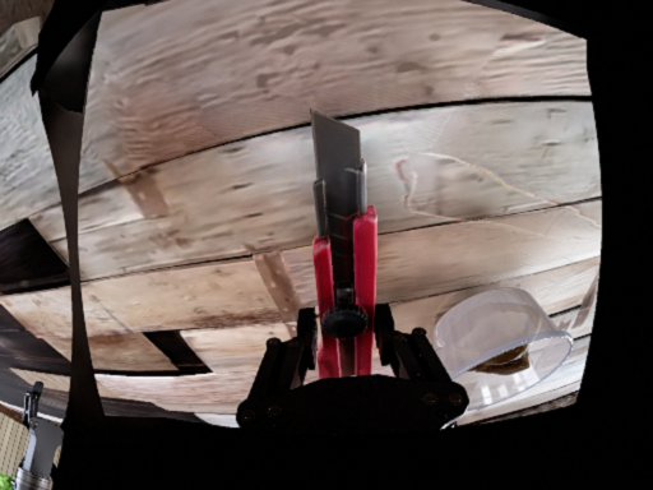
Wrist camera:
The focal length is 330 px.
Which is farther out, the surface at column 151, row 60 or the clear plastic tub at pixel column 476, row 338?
The clear plastic tub at pixel column 476, row 338.
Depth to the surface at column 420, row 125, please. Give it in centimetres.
13.4 centimetres.
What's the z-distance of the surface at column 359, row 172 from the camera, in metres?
0.123 metres.
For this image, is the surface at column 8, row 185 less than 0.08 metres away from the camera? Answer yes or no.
No.
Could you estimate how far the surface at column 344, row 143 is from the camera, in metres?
0.116 metres.
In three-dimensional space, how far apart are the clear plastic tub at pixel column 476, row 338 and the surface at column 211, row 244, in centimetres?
17.7 centimetres.
